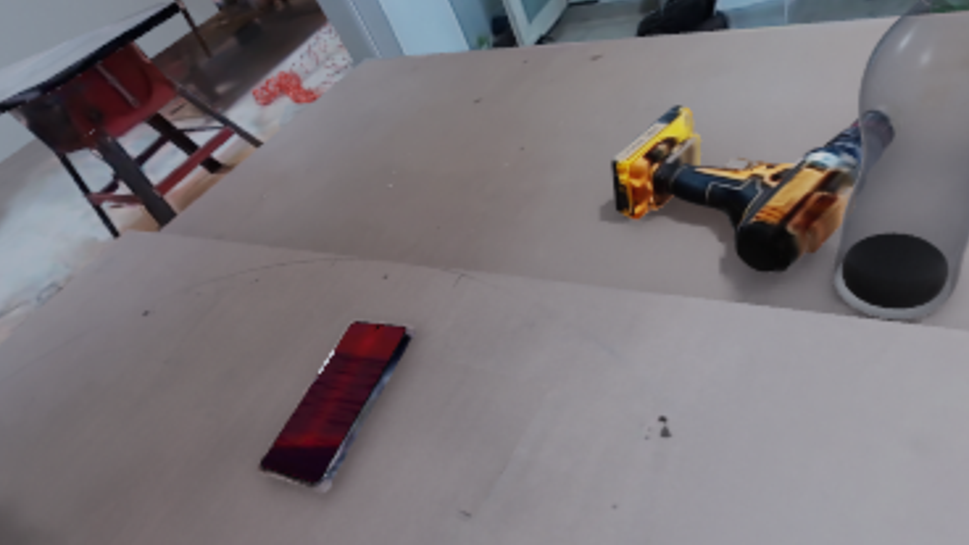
What is the longest dimension of the smartphone at pixel (340, 404)?
[A] 33 cm [B] 17 cm
B
Which one is farther, camera-wise: the clear plastic bottle at pixel (901, 225) or the smartphone at pixel (340, 404)?
[A] the smartphone [B] the clear plastic bottle
A
How far would I have to move to get from the smartphone at pixel (340, 404) to the clear plastic bottle at pixel (901, 225) in a straight line?
[A] 46 cm [B] 87 cm [C] 162 cm [D] 303 cm
A
